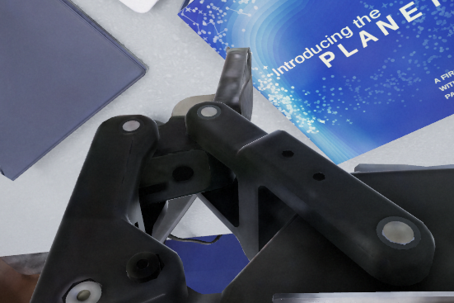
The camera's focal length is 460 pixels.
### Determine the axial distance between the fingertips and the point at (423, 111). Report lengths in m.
0.218m.

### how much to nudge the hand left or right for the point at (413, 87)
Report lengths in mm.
91mm to the right.

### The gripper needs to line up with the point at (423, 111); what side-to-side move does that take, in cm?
10.6cm to the right.

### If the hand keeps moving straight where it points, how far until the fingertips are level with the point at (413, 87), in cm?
21.4cm.

